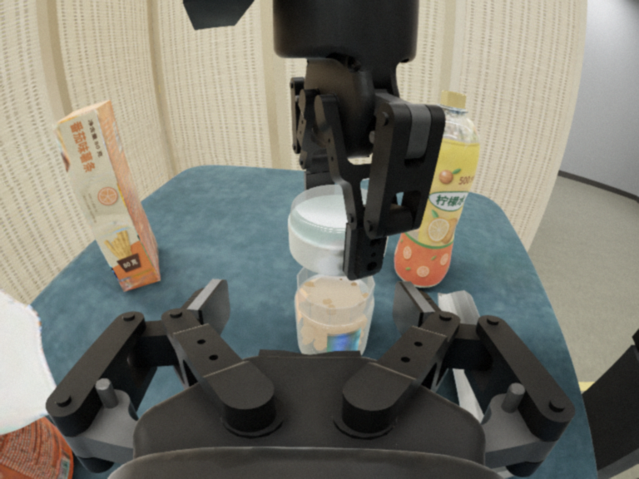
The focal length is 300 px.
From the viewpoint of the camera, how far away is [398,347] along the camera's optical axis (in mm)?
76

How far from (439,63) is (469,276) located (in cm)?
73.8

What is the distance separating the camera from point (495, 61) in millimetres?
701

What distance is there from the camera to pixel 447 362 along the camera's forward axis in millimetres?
99

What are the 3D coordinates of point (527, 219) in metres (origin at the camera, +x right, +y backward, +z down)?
(0.836, -0.985, -0.079)

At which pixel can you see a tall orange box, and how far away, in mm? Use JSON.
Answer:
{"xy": [82, 137], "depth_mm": 209}

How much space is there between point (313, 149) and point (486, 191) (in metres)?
1.000

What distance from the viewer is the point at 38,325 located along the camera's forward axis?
0.121 metres

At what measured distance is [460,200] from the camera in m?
0.266

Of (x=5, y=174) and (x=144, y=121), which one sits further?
(x=144, y=121)

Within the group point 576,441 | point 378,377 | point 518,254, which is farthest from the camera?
point 518,254

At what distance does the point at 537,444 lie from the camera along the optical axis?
0.047m

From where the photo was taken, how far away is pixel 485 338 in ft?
0.290

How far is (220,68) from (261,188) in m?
0.602

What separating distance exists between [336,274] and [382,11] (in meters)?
0.144

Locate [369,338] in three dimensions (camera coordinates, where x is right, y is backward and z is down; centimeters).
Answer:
(4.9, -27.8, 9.8)

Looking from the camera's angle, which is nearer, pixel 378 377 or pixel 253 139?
pixel 378 377

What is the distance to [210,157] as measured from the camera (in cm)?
107.2
